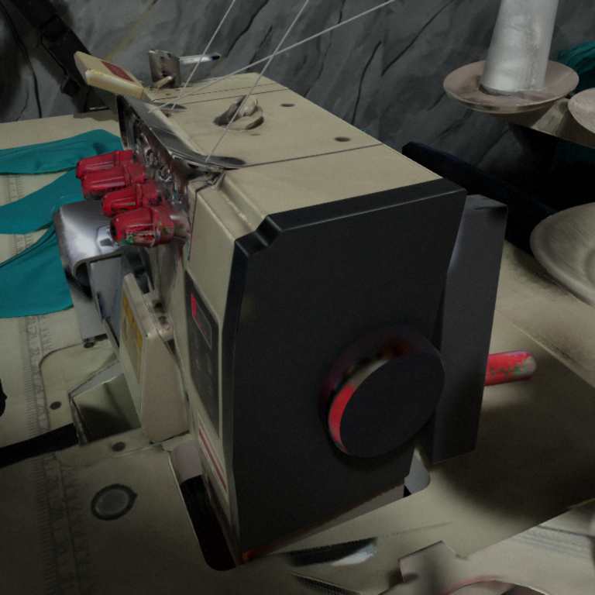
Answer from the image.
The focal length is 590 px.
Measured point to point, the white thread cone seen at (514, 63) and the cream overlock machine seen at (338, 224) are 12.1 inches apart.
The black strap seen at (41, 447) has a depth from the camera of 16.5 inches.
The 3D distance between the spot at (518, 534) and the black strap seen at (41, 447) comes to 12.5 inches.
